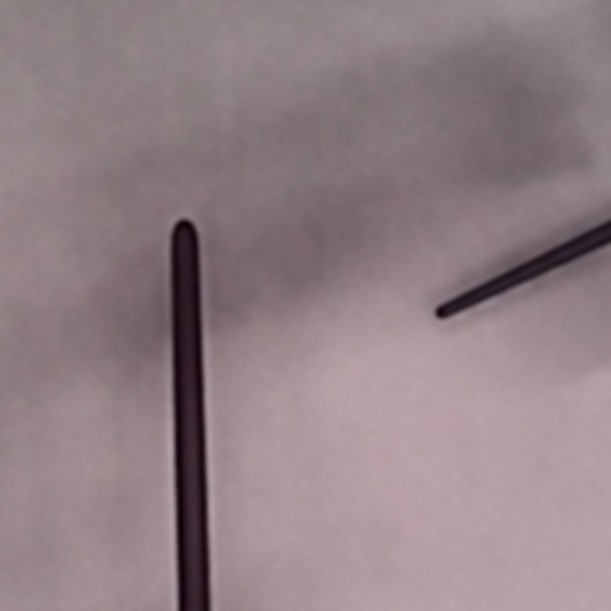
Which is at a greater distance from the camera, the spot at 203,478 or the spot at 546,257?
The spot at 546,257, I'd say.

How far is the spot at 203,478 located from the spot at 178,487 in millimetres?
Roughly 5 millimetres in a straight line.

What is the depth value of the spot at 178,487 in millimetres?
Estimated at 113 millimetres.

